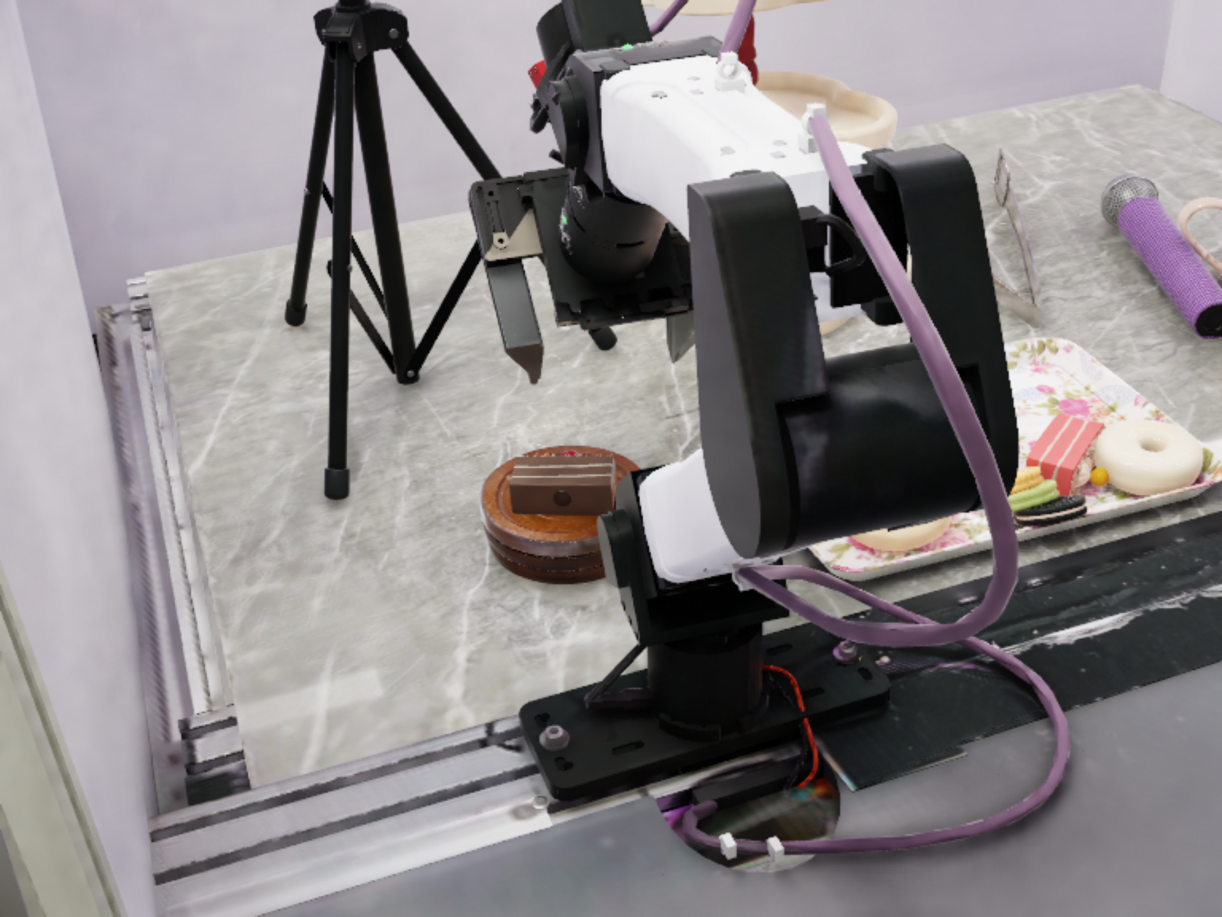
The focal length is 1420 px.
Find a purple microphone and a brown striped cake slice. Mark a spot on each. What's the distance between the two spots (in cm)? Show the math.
Purple microphone: pixel (1184, 287), depth ≈ 113.6 cm
Brown striped cake slice: pixel (556, 495), depth ≈ 90.6 cm
Gap in the image plane ≈ 52.0 cm
Depth gap = 113.6 − 90.6 = 23.0 cm
Distance = √(gap in the image plane² + depth gap²) = √(52.0² + 23.0²) = 56.9 cm
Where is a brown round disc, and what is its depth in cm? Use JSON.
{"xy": [552, 529], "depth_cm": 90.2}
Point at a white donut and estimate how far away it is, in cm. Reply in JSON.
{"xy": [1152, 457], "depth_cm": 93.4}
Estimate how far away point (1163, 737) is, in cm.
76.3
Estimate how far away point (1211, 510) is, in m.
0.937
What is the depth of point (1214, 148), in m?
1.447
